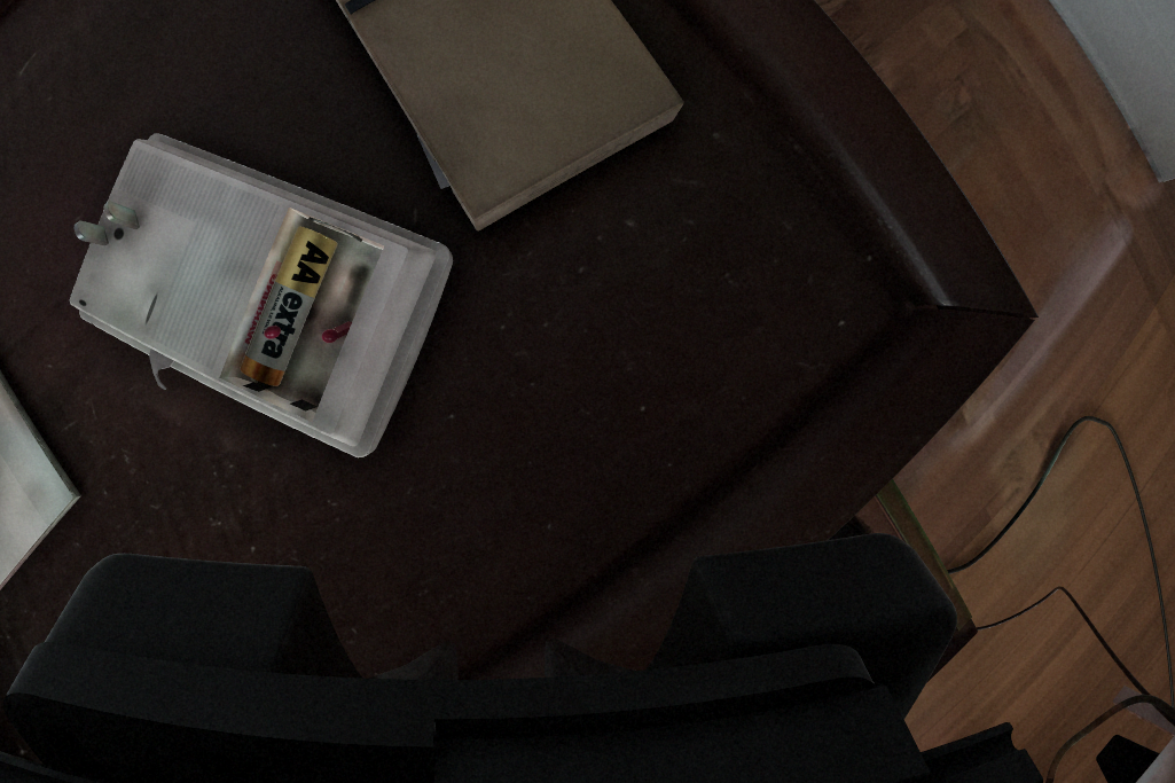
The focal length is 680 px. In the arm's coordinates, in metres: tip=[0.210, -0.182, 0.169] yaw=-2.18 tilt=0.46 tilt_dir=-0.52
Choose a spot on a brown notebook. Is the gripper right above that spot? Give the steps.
Brown notebook: at (511, 89)
Spot straight below the gripper: (507, 561)
Offset right in the image: about 0.006 m
Offset up in the image: about 0.157 m
Image right, in the arm's axes = (cos(yaw), sin(yaw)) = (cos(-2.18), sin(-2.18)) = (-0.572, -0.820)
Image up, in the arm's axes = (-sin(yaw), cos(yaw)) = (0.820, -0.572)
Move = offset right * image right + offset up * image up = 0.006 * (-0.572, -0.820) + 0.157 * (0.820, -0.572) = (0.125, -0.095) m
Goal = tip + move = (0.210, -0.182) + (0.125, -0.095) = (0.335, -0.277) m
Length of the move = sqrt(0.125^2 + (-0.095)^2) = 0.157 m
Lined up (within 0.02 m)? 0.157 >= 0.02, so no
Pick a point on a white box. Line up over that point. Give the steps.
White box: at (220, 253)
Spot straight below the gripper: (507, 561)
Offset right in the image: about -0.083 m
Offset up in the image: about 0.103 m
Image right, in the arm's axes = (cos(yaw), sin(yaw)) = (cos(-2.18), sin(-2.18)) = (-0.572, -0.820)
Image up, in the arm's axes = (-sin(yaw), cos(yaw)) = (0.820, -0.572)
Move = offset right * image right + offset up * image up = -0.083 * (-0.572, -0.820) + 0.103 * (0.820, -0.572) = (0.132, 0.009) m
Goal = tip + move = (0.210, -0.182) + (0.132, 0.009) = (0.342, -0.173) m
Length of the move = sqrt(0.132^2 + 0.009^2) = 0.132 m
Lined up before the move (within 0.02 m)? 0.132 >= 0.02, so no
